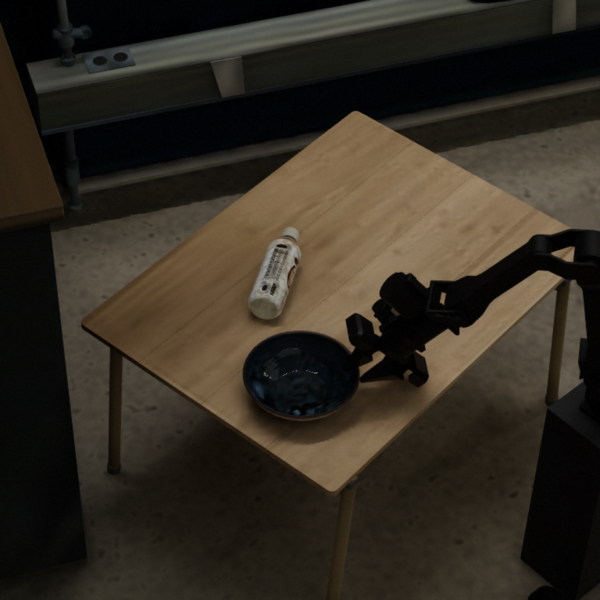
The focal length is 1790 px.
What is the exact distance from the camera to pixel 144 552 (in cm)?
347.9

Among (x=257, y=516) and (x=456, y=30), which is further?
(x=456, y=30)

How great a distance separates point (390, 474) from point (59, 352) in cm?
87.3

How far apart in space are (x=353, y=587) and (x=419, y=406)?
1.535 ft

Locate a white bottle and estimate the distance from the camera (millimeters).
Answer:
[276,266], 3303 millimeters

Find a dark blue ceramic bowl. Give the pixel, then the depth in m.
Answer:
[299, 387], 3.171 m

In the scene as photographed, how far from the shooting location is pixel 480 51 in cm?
428.8

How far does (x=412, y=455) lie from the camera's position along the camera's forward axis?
366.0cm

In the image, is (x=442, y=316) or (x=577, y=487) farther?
(x=577, y=487)

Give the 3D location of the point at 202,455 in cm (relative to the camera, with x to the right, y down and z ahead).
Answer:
(-19.8, 31.7, 364.9)

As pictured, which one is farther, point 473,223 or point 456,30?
point 456,30

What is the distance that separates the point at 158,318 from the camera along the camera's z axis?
129.64 inches

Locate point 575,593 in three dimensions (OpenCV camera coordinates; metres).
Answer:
(0.521, 0.555, 3.391)

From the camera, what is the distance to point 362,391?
317.8 centimetres

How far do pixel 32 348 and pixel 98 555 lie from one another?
24.59 inches

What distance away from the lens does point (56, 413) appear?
10.312 feet

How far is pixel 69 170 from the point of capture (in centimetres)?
405.2

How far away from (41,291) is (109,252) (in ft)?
3.73

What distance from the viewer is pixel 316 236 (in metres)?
3.45
